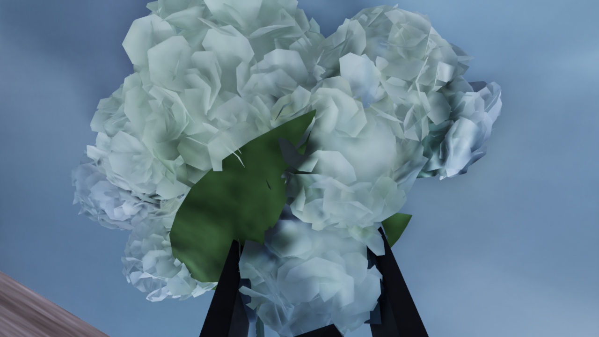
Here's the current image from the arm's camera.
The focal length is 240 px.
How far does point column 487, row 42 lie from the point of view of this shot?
134 millimetres
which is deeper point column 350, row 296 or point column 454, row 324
Point column 454, row 324
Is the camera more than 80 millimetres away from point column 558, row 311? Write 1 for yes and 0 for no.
1
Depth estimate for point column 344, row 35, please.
77 millimetres
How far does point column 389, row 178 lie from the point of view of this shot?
69 millimetres
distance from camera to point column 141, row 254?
127 millimetres
